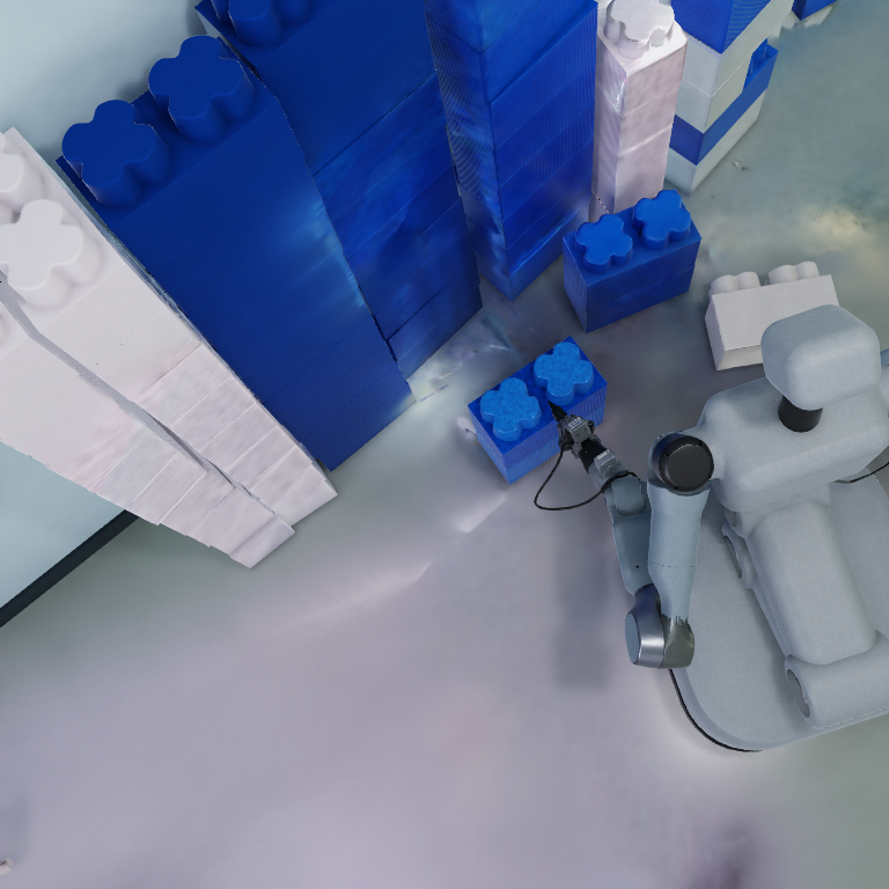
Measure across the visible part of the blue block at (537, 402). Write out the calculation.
Real size ~ 31.9 cm
Edges: (483, 439), (593, 365)
Apparent size = sqrt((593 - 483)**2 + (439 - 365)**2) = 133 px
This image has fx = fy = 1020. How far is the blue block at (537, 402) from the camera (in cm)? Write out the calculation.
Depth = focal length * real size / apparent size = 1020 * 31.9 / 133 = 244.6 cm
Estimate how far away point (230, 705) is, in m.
2.588
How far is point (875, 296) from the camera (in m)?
2.679
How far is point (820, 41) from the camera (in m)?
2.900
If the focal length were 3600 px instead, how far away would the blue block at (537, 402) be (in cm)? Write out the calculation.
Depth = focal length * real size / apparent size = 3600 * 31.9 / 133 = 863.5 cm
